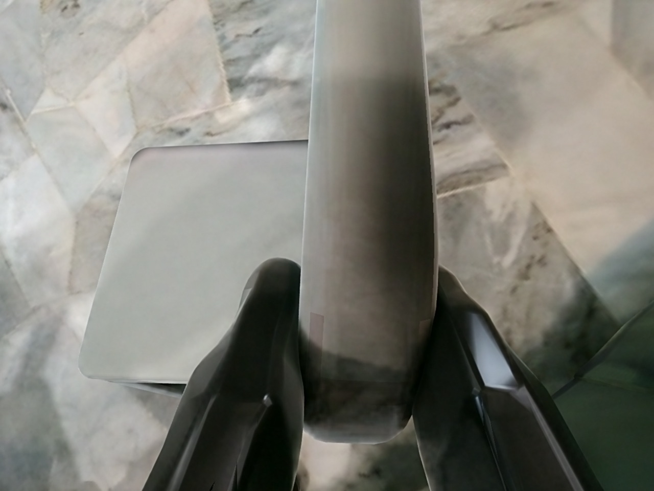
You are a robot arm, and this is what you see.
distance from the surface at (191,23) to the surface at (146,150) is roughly 21.5 inches
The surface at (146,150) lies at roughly 21.6 inches from the camera.
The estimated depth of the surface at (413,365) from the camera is 2.7 inches.
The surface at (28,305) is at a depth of 32.0 inches.
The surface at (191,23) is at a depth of 36.8 inches.
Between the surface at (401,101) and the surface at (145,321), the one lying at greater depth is the surface at (145,321).
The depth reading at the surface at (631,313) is 29.3 inches.
